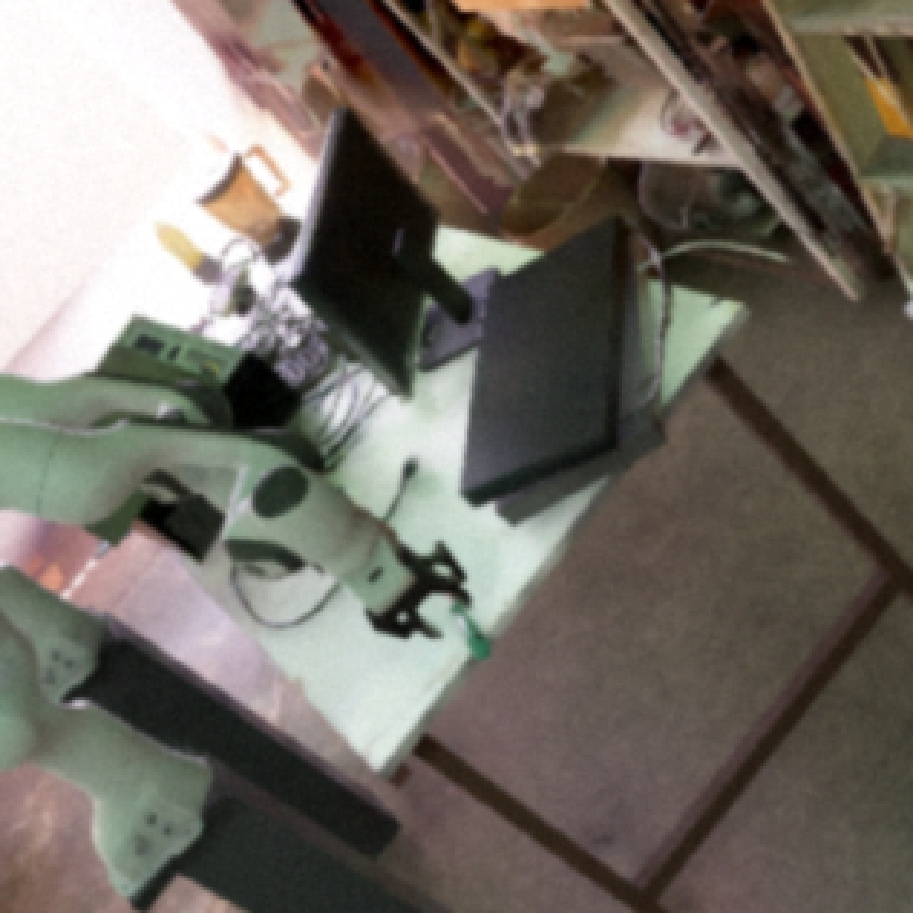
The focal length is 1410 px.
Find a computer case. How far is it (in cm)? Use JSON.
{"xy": [266, 390], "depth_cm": 246.1}
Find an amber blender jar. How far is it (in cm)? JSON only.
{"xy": [246, 194], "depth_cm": 295.6}
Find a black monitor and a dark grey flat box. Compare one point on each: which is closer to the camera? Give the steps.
Black monitor: at (361, 243), depth ≈ 215.3 cm
Dark grey flat box: at (528, 499), depth ≈ 186.0 cm
Depths: 186.0 < 215.3
Answer: dark grey flat box
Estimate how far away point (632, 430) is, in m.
1.773
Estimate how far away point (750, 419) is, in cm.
199.1
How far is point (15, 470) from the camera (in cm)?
162.3
